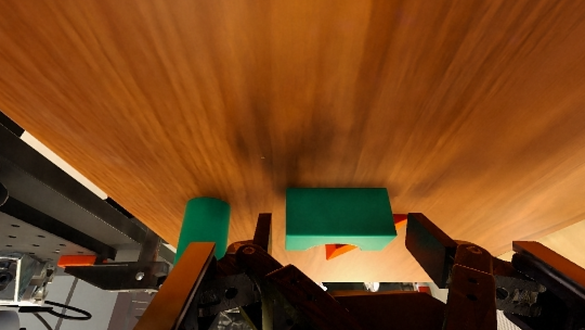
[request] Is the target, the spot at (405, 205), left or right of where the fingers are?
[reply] Right.
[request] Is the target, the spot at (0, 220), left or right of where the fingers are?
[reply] Left.
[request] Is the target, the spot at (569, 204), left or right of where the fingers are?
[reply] Right.
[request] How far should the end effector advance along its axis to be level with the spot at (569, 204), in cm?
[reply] 1.7 cm.
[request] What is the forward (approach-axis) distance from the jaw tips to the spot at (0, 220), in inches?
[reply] 1.2 in.
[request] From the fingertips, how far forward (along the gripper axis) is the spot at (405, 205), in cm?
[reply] 1.8 cm.
